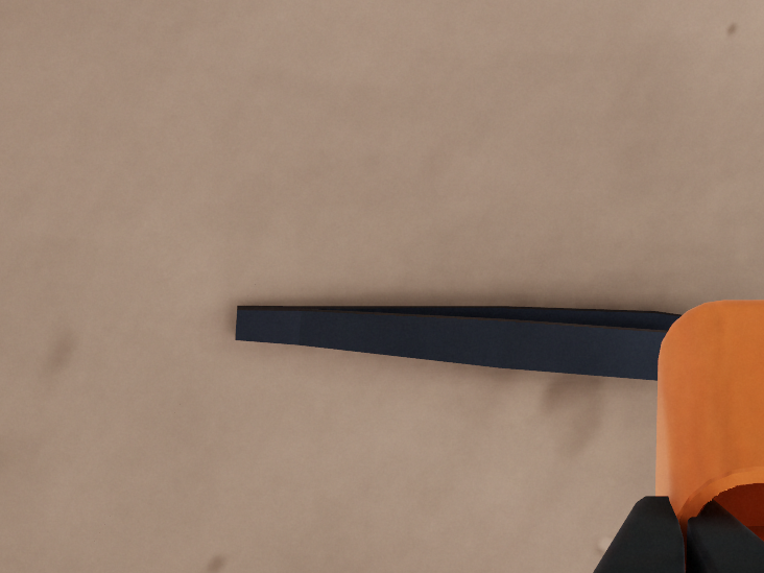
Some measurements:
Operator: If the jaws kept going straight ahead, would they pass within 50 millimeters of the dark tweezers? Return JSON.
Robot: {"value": true}
